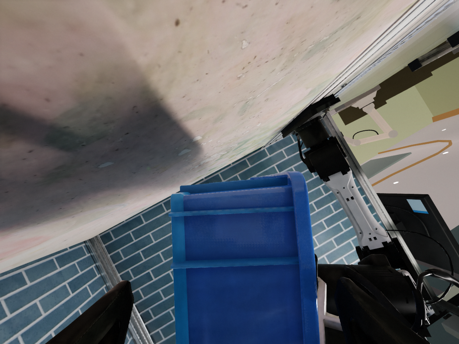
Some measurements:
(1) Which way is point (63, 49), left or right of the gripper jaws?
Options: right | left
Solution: left
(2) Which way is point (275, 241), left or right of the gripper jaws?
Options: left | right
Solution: right
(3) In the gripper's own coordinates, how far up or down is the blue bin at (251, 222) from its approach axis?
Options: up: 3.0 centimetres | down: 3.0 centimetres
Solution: up: 3.0 centimetres
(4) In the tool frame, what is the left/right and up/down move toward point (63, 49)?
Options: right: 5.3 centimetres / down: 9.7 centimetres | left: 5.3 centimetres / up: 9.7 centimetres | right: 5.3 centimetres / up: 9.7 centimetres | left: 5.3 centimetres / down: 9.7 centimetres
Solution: left: 5.3 centimetres / up: 9.7 centimetres
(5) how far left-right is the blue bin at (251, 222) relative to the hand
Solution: Right: 0.8 centimetres
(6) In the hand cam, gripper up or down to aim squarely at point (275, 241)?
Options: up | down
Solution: up
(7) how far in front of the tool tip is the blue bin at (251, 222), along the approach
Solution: 1.0 centimetres
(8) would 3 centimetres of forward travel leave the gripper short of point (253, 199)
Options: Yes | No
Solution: No
